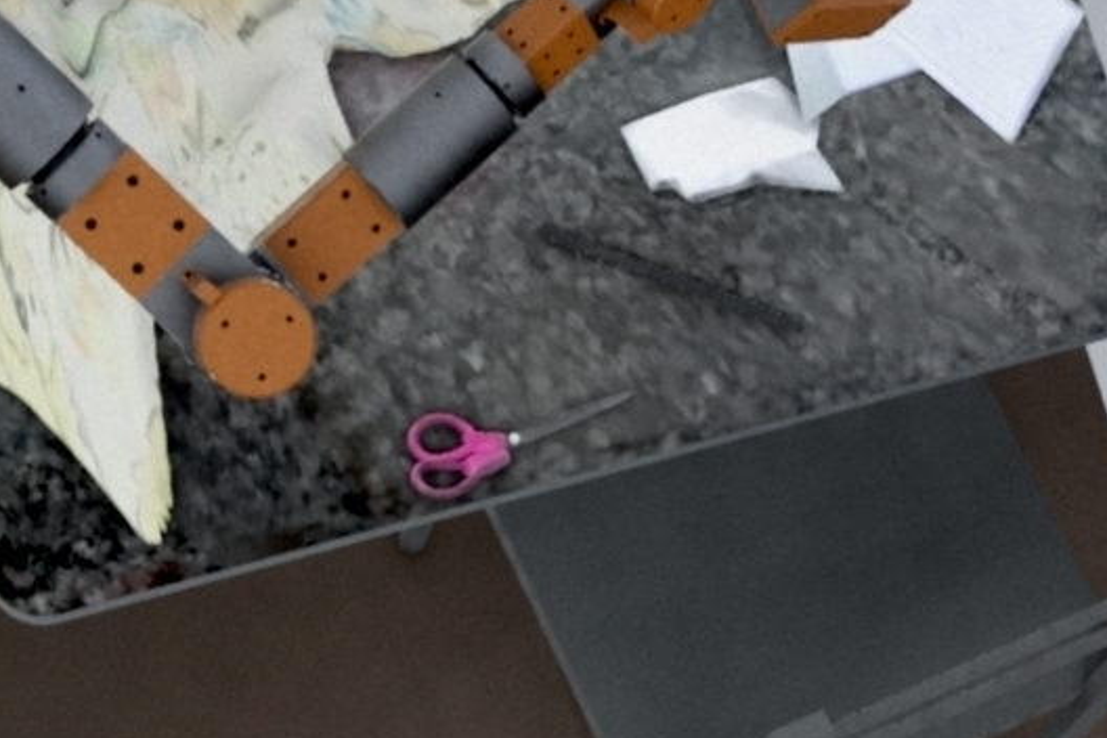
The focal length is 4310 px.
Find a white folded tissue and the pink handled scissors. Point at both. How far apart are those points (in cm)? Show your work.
White folded tissue: at (705, 162), depth ≈ 281.5 cm
Pink handled scissors: at (497, 445), depth ≈ 274.4 cm
Difference across the image ≈ 22.9 cm
Depth difference = 281.5 - 274.4 = 7.1 cm
Total distance = √(difference across the image² + depth difference²) = √(22.9² + 7.1²) = 24.0 cm
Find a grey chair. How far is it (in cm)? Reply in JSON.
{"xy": [732, 581], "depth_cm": 307.1}
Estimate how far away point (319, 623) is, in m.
3.485
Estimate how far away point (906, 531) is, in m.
3.102
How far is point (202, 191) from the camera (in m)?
2.729
